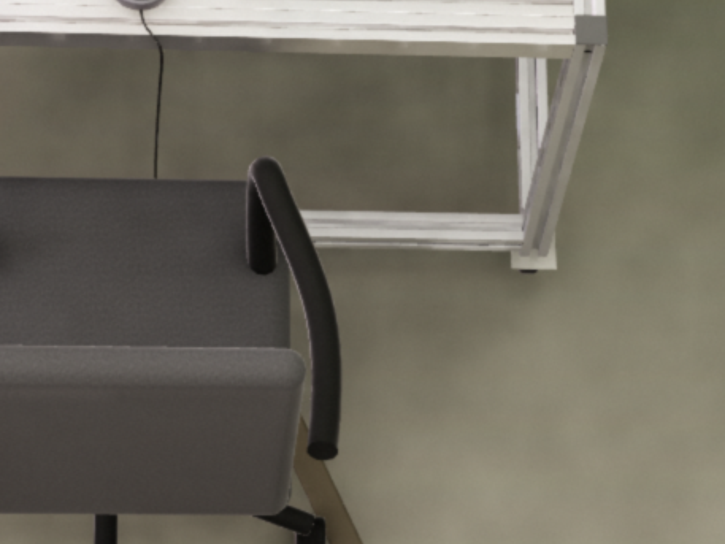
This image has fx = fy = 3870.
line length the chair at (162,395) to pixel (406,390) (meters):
1.06
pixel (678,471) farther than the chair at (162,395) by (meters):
1.00
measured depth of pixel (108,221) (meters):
4.93
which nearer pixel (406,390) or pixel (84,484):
pixel (84,484)
